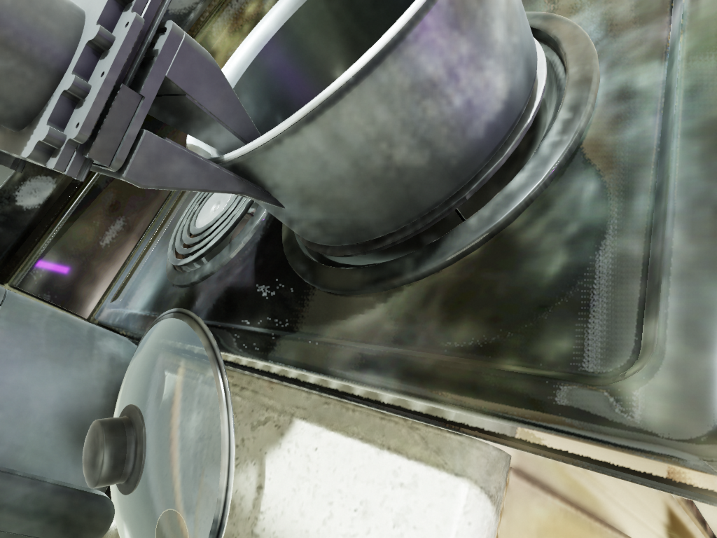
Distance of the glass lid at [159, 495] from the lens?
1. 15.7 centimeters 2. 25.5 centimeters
2.
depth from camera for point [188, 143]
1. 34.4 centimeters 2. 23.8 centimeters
2.
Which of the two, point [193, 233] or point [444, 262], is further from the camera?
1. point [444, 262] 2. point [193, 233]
2.
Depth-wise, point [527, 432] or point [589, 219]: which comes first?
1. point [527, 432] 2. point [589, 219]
1.
